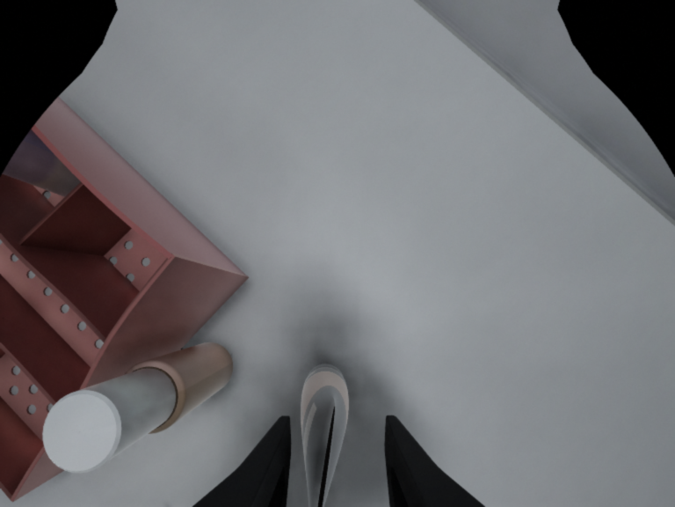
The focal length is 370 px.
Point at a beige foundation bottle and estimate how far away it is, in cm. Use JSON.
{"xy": [202, 375], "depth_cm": 18.2}
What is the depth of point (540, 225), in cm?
24.8
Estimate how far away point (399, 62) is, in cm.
26.3
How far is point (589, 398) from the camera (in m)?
0.233
